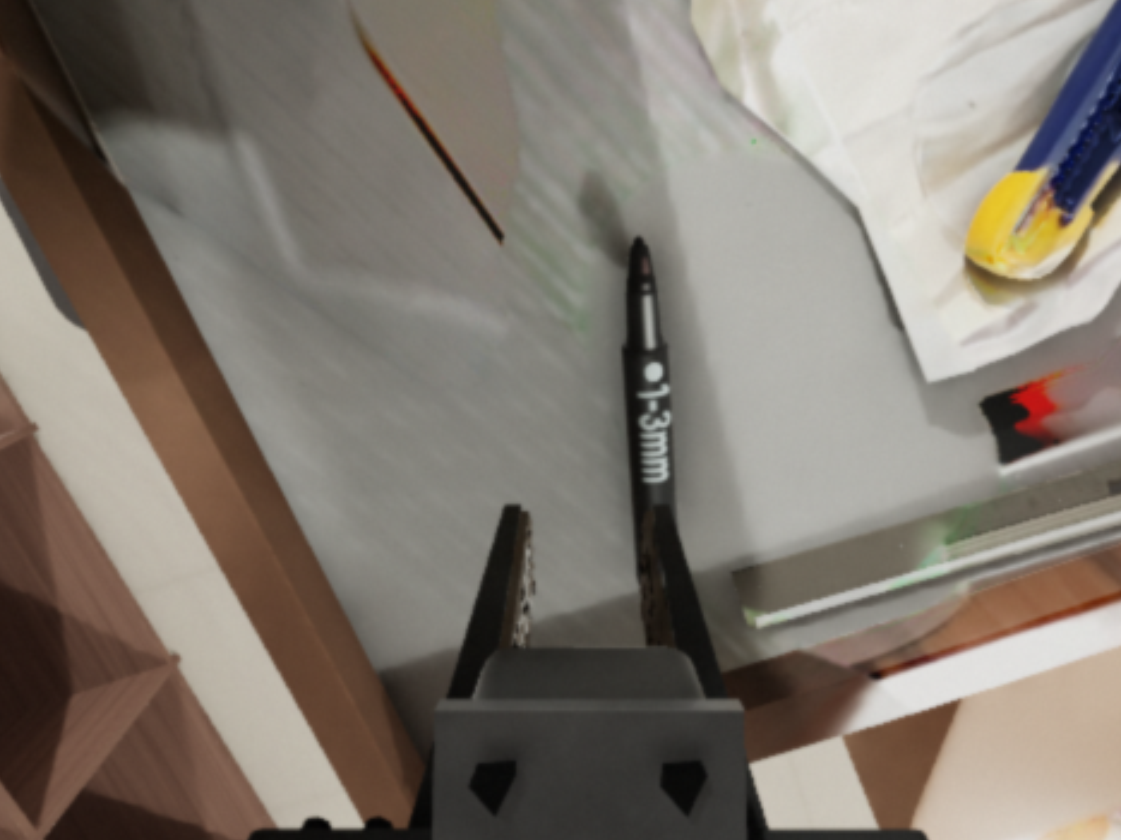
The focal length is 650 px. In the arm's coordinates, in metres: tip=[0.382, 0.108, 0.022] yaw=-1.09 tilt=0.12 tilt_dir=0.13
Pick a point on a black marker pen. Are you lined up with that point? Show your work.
Black marker pen: at (649, 363)
Going straight down, the gripper lands at: (578, 438)
Offset right in the picture: about 0.022 m
Offset up in the picture: about 0.032 m
Picture right, in the arm's axes = (cos(yaw), sin(yaw)) = (cos(-1.09), sin(-1.09)) = (0.462, -0.887)
Picture up, in the arm's axes = (-sin(yaw), cos(yaw)) = (0.887, 0.462)
Move = offset right * picture right + offset up * picture up = 0.022 * (0.462, -0.887) + 0.032 * (0.887, 0.462) = (0.039, -0.005) m
Target = tip + move = (0.382, 0.108) + (0.039, -0.005) = (0.421, 0.103) m
Length of the move = sqrt(0.039^2 + (-0.005)^2) = 0.039 m
Lined up (within 0.02 m)? 0.039 >= 0.02, so no
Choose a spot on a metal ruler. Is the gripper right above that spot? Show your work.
Metal ruler: at (810, 586)
Going straight down, the gripper lands at: (578, 438)
Offset right in the picture: about 0.086 m
Offset up in the picture: about -0.060 m
Picture right, in the arm's axes = (cos(yaw), sin(yaw)) = (cos(-1.09), sin(-1.09)) = (0.462, -0.887)
Picture up, in the arm's axes = (-sin(yaw), cos(yaw)) = (0.887, 0.462)
Move = offset right * picture right + offset up * picture up = 0.086 * (0.462, -0.887) + (-0.060) * (0.887, 0.462) = (-0.013, -0.104) m
Target = tip + move = (0.382, 0.108) + (-0.013, -0.104) = (0.369, 0.004) m
Length of the move = sqrt((-0.013)^2 + (-0.104)^2) = 0.105 m
Lined up (within 0.02 m)? 0.105 >= 0.02, so no
